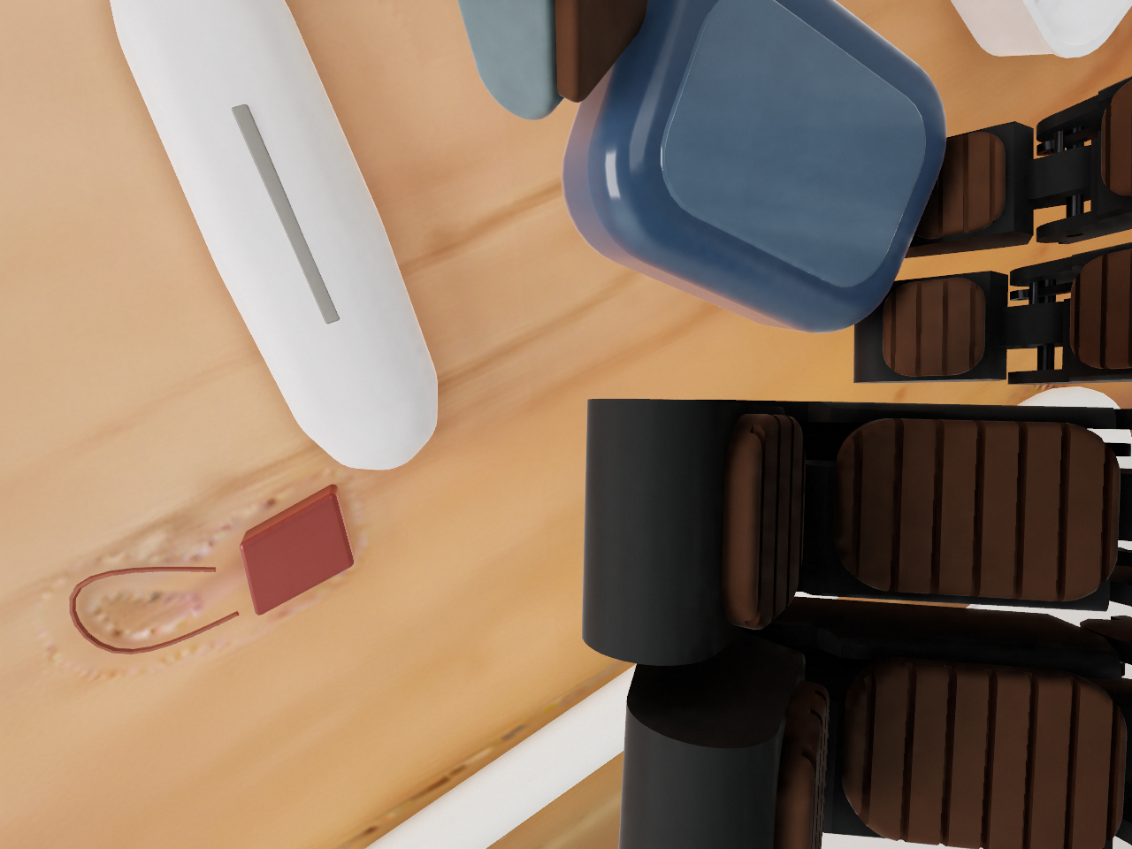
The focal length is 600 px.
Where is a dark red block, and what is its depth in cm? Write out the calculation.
Position in the image: (279, 560)
Endpoints: (277, 513), (315, 586)
Size in pixels = √((315 − 277)² + (586 − 513)²) = 82 px
Real size ≈ 2.1 cm
Depth = focal length × real size / size in pixels = 600 × 2.1 / 82 = 15.4 cm
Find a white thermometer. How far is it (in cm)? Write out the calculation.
Position in the image: (244, 172)
Endpoints: (210, 252), (366, 184)
Size in pixels = √((366 − 210)² + (252 − 184)²) = 170 px
Real size ≈ 3.5 cm
Depth = focal length × real size / size in pixels = 600 × 3.5 / 170 = 12.4 cm
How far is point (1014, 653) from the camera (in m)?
0.061
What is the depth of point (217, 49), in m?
0.113
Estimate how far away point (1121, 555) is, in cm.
6.6
